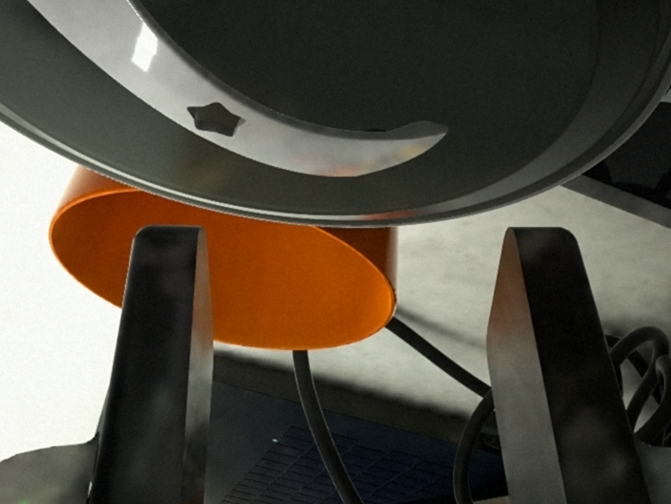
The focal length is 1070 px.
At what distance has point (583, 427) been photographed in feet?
0.301

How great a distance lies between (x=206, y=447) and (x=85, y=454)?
23mm

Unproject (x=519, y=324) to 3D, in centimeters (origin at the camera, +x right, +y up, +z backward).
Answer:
(1.8, -0.7, -10.5)

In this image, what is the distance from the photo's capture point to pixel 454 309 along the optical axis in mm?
430

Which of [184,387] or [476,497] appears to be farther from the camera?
[476,497]

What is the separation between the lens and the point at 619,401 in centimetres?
9.4

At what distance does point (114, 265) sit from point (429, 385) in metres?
0.279

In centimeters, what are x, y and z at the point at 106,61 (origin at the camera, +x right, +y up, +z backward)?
(-2.8, 2.3, -13.0)

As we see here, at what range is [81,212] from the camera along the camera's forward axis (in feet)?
0.800

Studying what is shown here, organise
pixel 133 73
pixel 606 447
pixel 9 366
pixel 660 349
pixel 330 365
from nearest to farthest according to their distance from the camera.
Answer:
pixel 606 447 < pixel 133 73 < pixel 660 349 < pixel 330 365 < pixel 9 366

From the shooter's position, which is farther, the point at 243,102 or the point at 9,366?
the point at 9,366

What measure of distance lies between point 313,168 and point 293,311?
0.123 metres

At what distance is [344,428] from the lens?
0.541m

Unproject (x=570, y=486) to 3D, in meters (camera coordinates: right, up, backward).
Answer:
(0.019, -0.019, -0.088)

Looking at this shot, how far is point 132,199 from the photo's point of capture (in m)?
0.263

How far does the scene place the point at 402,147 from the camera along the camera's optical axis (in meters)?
0.146

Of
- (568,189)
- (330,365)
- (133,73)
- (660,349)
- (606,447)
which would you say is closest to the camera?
(606,447)

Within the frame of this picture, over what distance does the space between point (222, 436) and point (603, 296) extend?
26.8 cm

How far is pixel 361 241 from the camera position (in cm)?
21.1

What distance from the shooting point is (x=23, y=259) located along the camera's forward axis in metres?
0.460

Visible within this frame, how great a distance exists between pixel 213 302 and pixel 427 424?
0.922 feet

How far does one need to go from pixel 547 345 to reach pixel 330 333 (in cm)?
16.3
